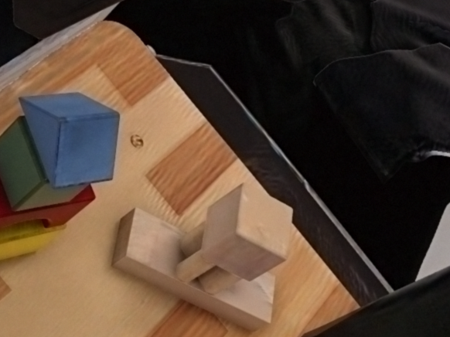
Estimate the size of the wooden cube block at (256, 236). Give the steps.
Real span ≈ 4.6 cm
Endpoints: (207, 212), (289, 253)
Apparent span = sqrt((289 - 207)^2 + (253 - 212)^2) = 92 px
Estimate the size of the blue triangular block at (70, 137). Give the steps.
Real span ≈ 3.3 cm
Endpoints: (34, 143), (118, 130)
Apparent span = sqrt((118 - 34)^2 + (143 - 130)^2) = 85 px
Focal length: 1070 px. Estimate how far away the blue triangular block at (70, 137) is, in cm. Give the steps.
Distance from the camera = focal length * real span / apparent span = 1070 * 3.3 / 85 = 41.5 cm
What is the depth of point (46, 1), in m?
0.34
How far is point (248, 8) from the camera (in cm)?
70.8
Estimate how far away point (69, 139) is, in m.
0.41
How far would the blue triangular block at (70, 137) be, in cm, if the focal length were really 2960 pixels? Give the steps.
Distance from the camera = focal length * real span / apparent span = 2960 * 3.3 / 85 = 114.9 cm
